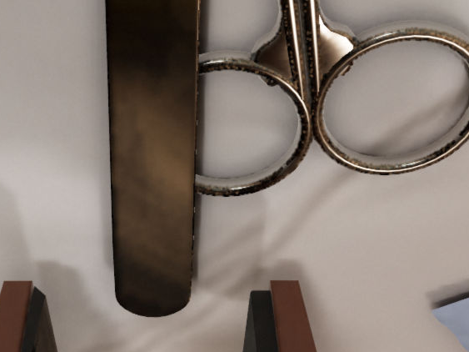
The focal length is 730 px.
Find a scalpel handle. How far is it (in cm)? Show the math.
Position in the image: (152, 105)
Endpoints: (106, 55), (198, 55)
Span in the image = 198 − 106 = 92 px
Real span ≈ 1.1 cm
Distance from the camera = focal length × real span / span in the image = 730 × 1.1 / 92 = 8.7 cm
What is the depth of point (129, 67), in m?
0.09
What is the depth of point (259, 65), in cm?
9.3
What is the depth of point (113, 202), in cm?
10.6
